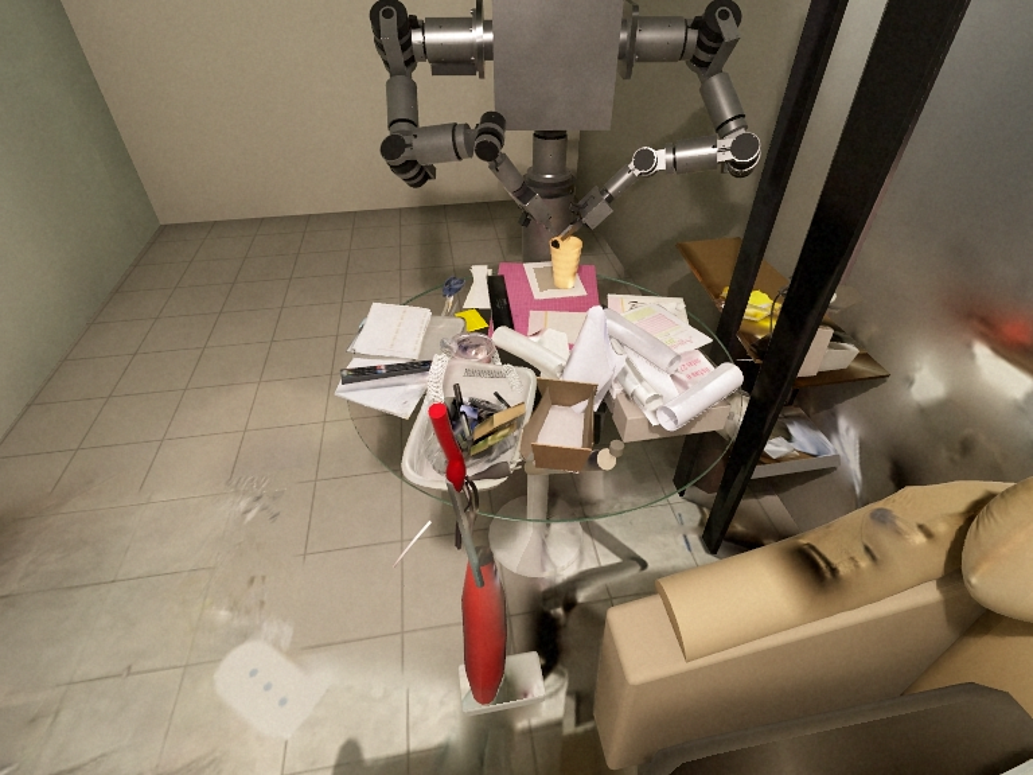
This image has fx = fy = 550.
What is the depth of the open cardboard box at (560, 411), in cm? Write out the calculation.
True size ≈ 17.8 cm
Endpoints: (553, 469), (564, 380)
Size in the image = sqrt((564 - 553)^2 + (469 - 380)^2) = 90 px
Distance = focal length * true size / size in the image = 550 * 17.8 / 90 = 108.8 cm
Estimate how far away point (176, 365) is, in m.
2.533
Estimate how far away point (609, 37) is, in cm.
135.6
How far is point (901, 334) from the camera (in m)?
1.352
